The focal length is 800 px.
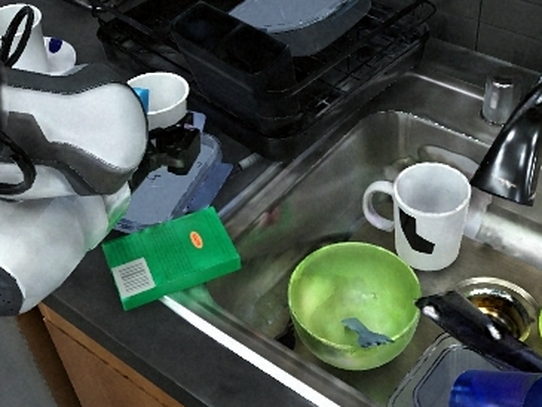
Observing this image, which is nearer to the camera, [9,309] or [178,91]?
[9,309]

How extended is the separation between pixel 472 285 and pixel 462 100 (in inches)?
9.10

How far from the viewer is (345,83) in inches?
38.64

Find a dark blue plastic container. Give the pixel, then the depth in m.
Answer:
[501, 398], 0.727 m

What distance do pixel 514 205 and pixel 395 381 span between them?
0.27 metres

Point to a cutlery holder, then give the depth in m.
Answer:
(219, 75), 0.886 m

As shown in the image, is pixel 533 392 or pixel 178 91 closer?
pixel 533 392

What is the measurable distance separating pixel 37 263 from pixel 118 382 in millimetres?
382

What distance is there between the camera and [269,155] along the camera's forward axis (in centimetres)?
93.0

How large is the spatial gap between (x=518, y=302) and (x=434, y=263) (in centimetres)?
10.6

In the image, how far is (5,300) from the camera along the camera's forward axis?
61.6 centimetres

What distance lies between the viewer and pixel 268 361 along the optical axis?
753 millimetres

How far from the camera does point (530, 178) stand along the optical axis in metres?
0.66

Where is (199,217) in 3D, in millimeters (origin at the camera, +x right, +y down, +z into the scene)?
(-77, 15, 868)

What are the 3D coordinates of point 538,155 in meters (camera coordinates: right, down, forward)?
(0.220, -0.040, 0.662)

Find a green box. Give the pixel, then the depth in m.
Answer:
(156, 260), 0.828 m

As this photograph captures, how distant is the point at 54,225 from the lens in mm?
647

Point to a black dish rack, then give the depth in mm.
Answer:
(325, 77), 1038 mm

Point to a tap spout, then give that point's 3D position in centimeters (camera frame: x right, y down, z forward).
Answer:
[507,168], at (19.6, -2.9, 66.8)

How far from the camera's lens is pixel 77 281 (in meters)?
0.85

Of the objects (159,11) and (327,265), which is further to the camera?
(159,11)

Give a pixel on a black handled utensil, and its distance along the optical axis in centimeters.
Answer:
(459,315), 83.2 centimeters

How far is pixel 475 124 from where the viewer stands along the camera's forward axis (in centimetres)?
97.4
